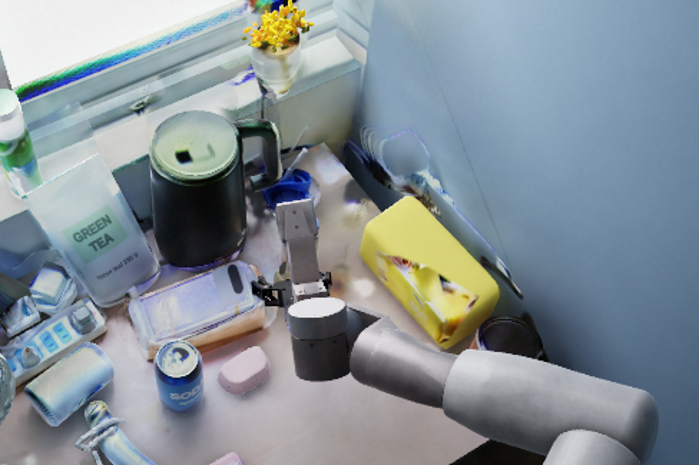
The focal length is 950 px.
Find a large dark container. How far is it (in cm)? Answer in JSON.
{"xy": [218, 205], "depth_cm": 133.6}
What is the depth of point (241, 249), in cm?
148.4
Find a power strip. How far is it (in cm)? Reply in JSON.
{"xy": [72, 334], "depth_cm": 138.6}
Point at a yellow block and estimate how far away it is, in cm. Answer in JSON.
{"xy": [416, 275], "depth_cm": 136.5}
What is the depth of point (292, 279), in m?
1.158
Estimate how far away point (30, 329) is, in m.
1.389
